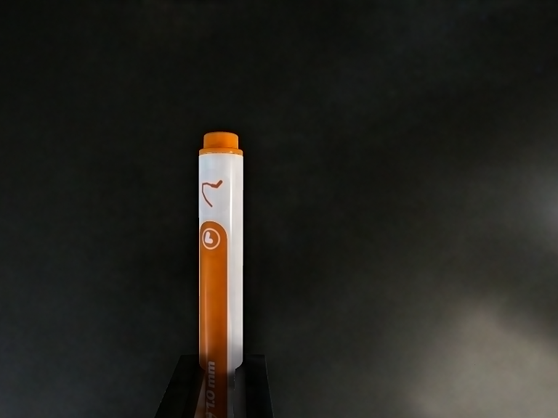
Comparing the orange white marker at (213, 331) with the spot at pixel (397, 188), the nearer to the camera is the orange white marker at (213, 331).
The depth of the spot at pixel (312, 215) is 9.3 centimetres.
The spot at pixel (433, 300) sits 9.9 centimetres from the camera.
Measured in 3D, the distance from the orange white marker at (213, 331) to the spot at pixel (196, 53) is 8.1 centimetres.
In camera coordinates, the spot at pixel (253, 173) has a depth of 9.1 centimetres.
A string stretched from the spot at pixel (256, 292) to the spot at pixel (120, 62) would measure 8.5 centimetres.
